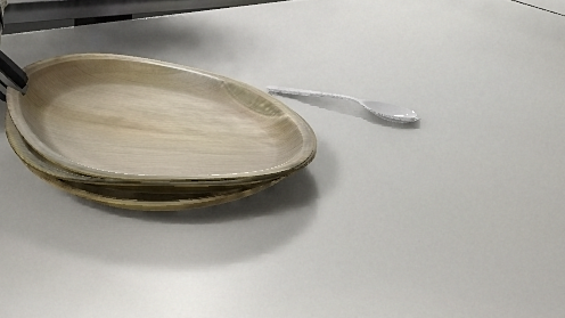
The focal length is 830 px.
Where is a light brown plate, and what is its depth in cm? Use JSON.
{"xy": [156, 131], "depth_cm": 71.9}
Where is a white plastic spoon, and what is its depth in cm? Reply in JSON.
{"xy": [396, 112], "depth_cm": 89.2}
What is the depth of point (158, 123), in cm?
73.4
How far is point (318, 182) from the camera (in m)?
0.72
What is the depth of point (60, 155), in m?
0.61
